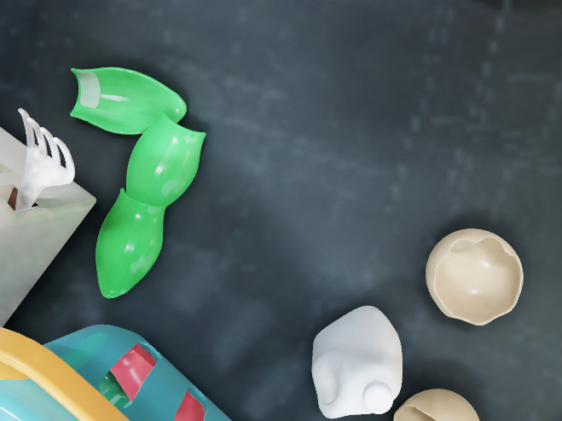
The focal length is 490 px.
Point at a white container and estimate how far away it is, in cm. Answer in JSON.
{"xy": [369, 371], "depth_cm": 20.1}
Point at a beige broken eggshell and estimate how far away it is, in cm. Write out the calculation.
Location: (489, 275)
Edge pixels: (427, 260), (520, 290)
Apparent size = √((520 − 427)² + (290 − 260)²) = 98 px
Physical size ≈ 4.7 cm
Depth = focal length × physical size ÷ apparent size = 490 × 4.7 ÷ 98 = 23.5 cm
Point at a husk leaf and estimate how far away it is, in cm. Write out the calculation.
Location: (123, 100)
Edge pixels: (76, 100), (184, 102)
Apparent size = √((184 − 76)² + (102 − 100)²) = 108 px
Physical size ≈ 5.6 cm
Depth = focal length × physical size ÷ apparent size = 490 × 5.6 ÷ 108 = 25.4 cm
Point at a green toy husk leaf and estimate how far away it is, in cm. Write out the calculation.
Location: (121, 262)
Edge pixels: (107, 298), (144, 202)
Apparent size = √((144 − 107)² + (298 − 202)²) = 103 px
Physical size ≈ 5.6 cm
Depth = focal length × physical size ÷ apparent size = 490 × 5.6 ÷ 103 = 26.6 cm
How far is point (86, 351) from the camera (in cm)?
19.6
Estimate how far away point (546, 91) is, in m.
0.251
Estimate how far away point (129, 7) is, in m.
0.253
